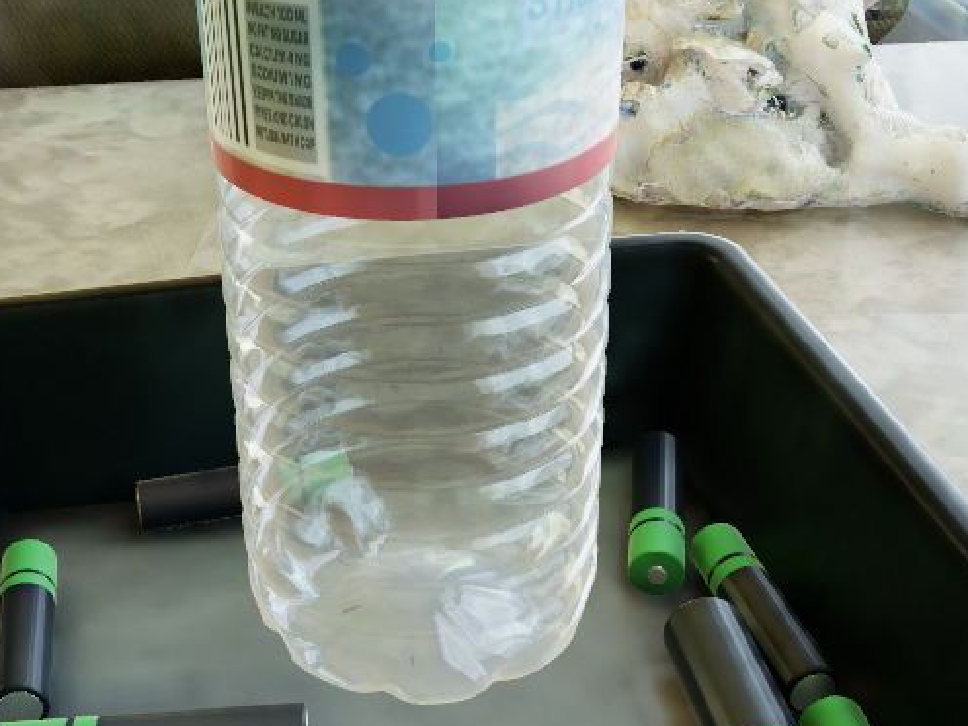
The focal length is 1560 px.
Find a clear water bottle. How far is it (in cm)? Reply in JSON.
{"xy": [399, 258], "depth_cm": 22.2}
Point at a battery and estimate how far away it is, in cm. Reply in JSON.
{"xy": [28, 629], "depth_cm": 27.4}
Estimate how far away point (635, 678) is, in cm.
27.1
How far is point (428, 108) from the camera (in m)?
0.210
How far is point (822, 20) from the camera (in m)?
0.432
